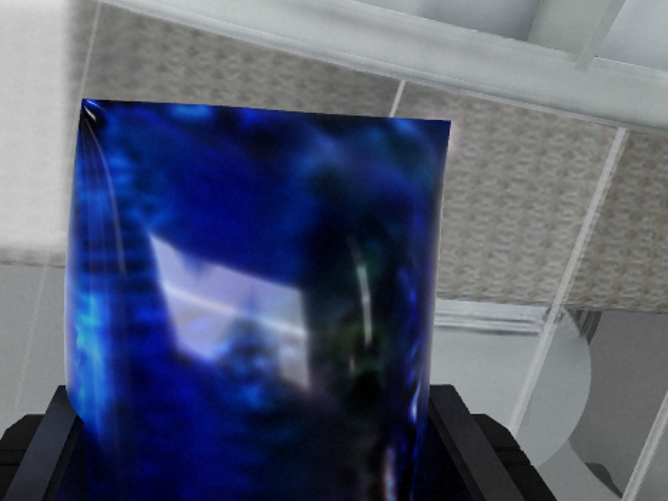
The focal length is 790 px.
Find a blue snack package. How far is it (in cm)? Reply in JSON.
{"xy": [230, 246], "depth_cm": 10.6}
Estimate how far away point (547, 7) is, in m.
0.125
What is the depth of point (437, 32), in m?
0.109
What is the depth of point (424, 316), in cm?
11.1
